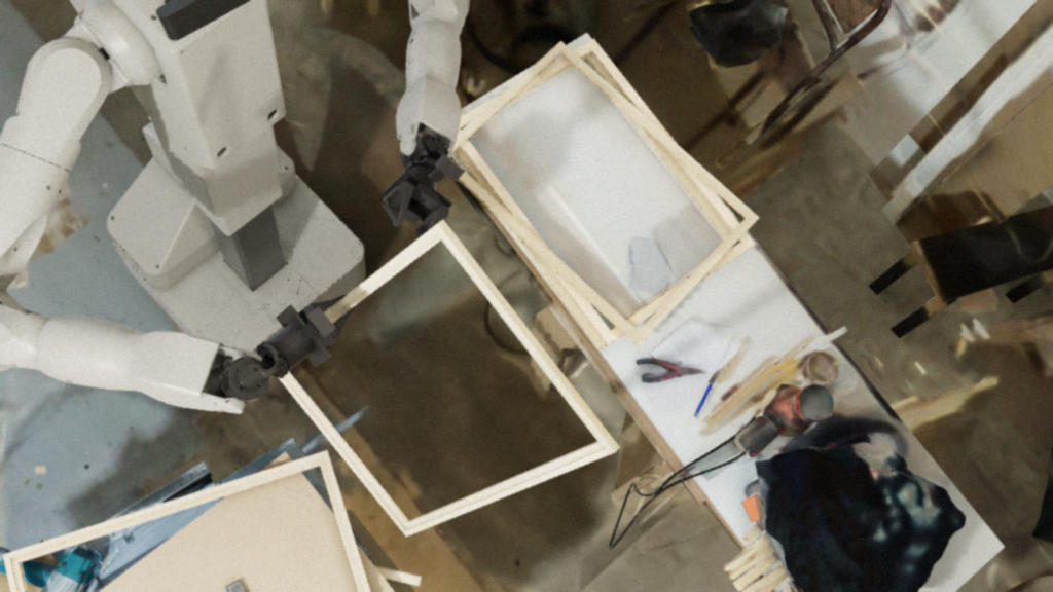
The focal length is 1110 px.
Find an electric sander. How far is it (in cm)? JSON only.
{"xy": [795, 415], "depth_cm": 233.0}
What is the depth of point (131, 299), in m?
3.181
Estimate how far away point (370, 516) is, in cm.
306.3
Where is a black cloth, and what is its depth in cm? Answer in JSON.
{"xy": [872, 513], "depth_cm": 221.2}
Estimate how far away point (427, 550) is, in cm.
305.1
